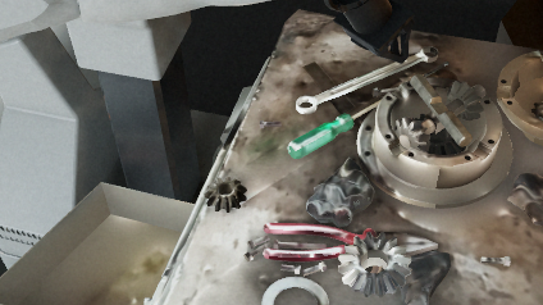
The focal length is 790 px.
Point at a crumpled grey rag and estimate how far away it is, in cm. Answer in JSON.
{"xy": [337, 208], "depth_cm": 105.9}
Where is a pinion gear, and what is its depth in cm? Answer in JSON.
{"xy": [217, 199], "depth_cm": 109.2}
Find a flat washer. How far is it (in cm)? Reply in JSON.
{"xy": [267, 296], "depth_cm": 100.5}
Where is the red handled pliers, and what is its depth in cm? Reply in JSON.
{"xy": [334, 233], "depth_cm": 104.3}
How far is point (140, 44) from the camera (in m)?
1.278
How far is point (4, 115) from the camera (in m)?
1.596
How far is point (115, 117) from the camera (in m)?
1.481
